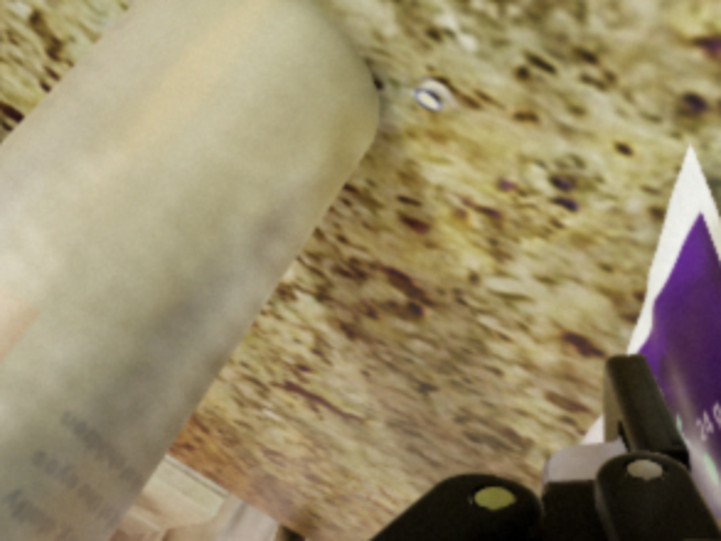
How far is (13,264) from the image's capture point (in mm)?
145

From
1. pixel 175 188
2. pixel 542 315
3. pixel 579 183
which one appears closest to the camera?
pixel 175 188

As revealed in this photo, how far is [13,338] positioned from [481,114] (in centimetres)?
8.8

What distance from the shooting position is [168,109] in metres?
0.158

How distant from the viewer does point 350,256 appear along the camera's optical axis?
0.835 ft

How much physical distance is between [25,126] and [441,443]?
21.3 centimetres

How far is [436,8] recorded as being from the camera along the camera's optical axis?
161 mm

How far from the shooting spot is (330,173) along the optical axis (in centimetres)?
17.8

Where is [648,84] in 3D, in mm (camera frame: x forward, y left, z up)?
(152, -46, 30)

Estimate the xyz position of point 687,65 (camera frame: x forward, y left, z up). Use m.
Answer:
(0.144, -0.050, 0.032)

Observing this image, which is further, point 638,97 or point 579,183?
point 579,183

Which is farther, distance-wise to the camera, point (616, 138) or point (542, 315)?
point (542, 315)

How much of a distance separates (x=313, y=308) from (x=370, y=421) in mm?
78

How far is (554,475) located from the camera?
13.0cm

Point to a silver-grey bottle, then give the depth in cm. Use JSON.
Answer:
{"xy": [151, 207], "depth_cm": 15.2}

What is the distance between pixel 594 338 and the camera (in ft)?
0.750

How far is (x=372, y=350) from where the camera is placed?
0.985 feet

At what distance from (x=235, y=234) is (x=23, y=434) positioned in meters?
0.043
